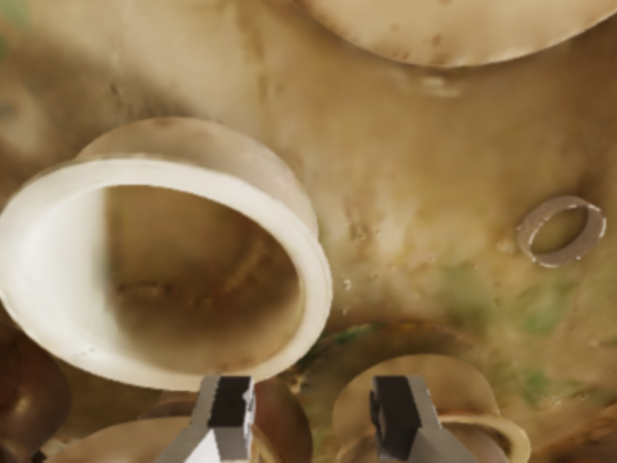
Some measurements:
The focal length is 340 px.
Query: Depth ordering question: the point at x=310, y=319 in front of the point at x=183, y=407 relative to the camera? (yes/no)
Result: yes
Query: What's the distance to the small ring at x=598, y=221 from the camera position (inches)?
Result: 8.6
Query: How far apart, point to point, are the small ring at x=598, y=221 and the point at x=183, y=407 (inches)?
Result: 11.4
Query: How far does the camera sit from the point at x=596, y=2 (inches)?
Result: 5.9
Query: What's the depth of the point at x=66, y=233 in this frame (inches)?
Result: 6.4
Query: The point at x=278, y=307 is how far from the camera (inches)?
Result: 7.7
